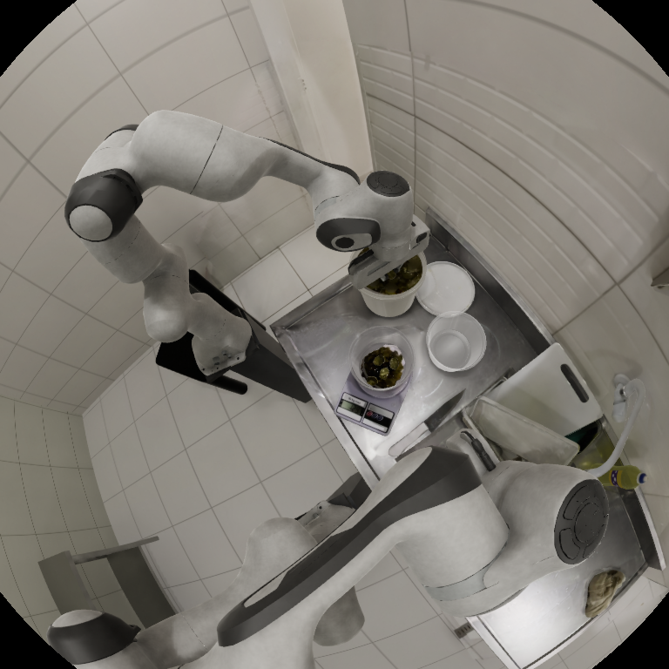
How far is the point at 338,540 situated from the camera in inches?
6.75

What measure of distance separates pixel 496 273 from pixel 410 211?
42.7cm

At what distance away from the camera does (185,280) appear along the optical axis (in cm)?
59.2

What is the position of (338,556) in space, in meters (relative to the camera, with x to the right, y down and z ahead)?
(0.003, 0.148, 0.155)

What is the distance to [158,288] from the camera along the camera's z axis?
0.53 m

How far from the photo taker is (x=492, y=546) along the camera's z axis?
6.39 inches

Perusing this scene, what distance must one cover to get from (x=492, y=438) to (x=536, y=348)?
307mm

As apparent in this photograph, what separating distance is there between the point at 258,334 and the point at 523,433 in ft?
2.90

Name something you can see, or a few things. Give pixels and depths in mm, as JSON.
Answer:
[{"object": "white cutting board", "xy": [542, 398], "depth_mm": 643}, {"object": "white wall tap spout", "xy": [631, 384], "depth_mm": 368}, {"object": "clear round container", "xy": [369, 337], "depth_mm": 720}, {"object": "kitchen knife", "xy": [427, 426], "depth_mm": 700}, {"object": "empty translucent tub", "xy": [456, 343], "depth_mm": 769}, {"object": "off-white rectangular tray", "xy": [508, 429], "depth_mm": 716}]

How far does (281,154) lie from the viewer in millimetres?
402

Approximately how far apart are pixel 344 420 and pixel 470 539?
60.4cm

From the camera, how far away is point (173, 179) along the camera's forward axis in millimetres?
295

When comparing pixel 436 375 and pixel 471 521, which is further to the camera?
pixel 436 375

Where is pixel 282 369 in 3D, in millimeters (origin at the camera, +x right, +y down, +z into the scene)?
(-207, 141, 1145)

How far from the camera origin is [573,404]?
1.847 ft

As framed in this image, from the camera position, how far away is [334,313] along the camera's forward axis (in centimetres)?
87.4

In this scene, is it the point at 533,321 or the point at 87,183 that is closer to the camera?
the point at 87,183

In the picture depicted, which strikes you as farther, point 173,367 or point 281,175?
point 173,367
